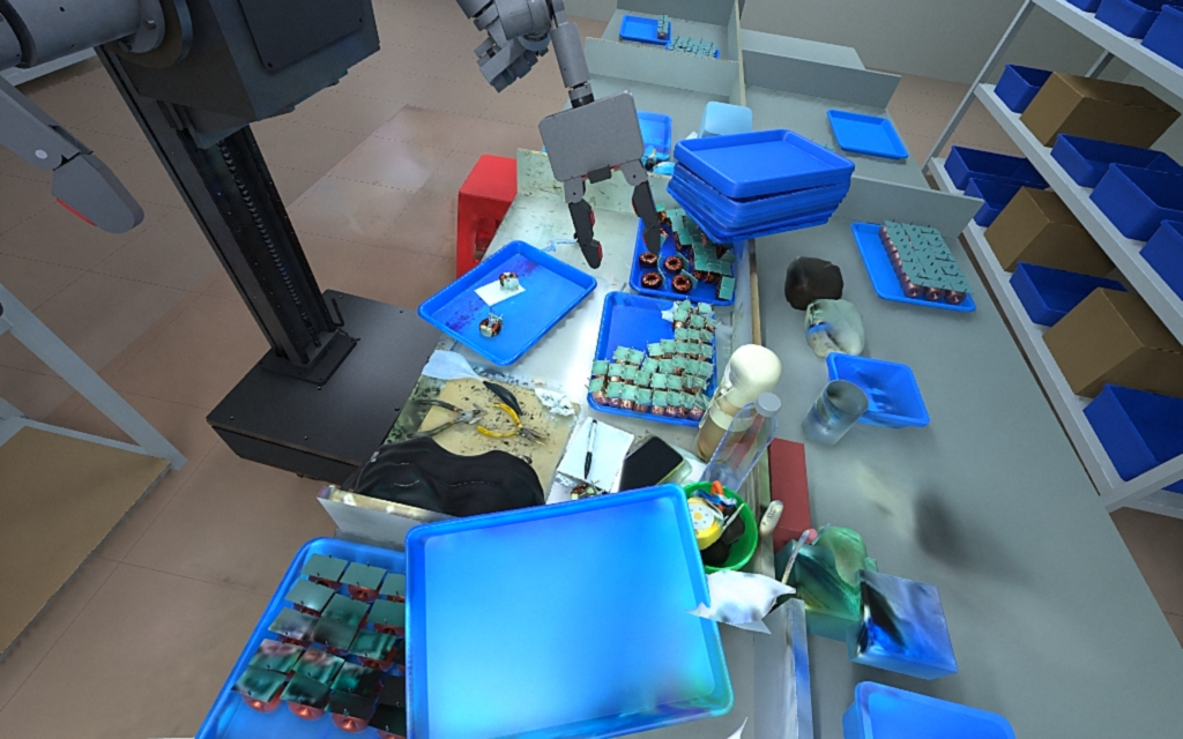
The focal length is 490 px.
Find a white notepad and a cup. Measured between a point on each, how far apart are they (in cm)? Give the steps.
White notepad: at (610, 458), depth ≈ 84.5 cm
Cup: at (832, 408), depth ≈ 84.4 cm
Gap across the image ≈ 39.2 cm
Depth gap = 84.5 − 84.4 = 0.1 cm
Straight-line distance = √(gap across the image² + depth gap²) = √(39.2² + 0.1²) = 39.2 cm
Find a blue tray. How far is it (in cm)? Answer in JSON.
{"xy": [458, 300], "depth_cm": 107.2}
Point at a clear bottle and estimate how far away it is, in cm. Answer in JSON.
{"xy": [733, 447], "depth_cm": 68.3}
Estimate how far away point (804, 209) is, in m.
1.076
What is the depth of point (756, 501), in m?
0.712
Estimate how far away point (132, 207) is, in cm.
40.1
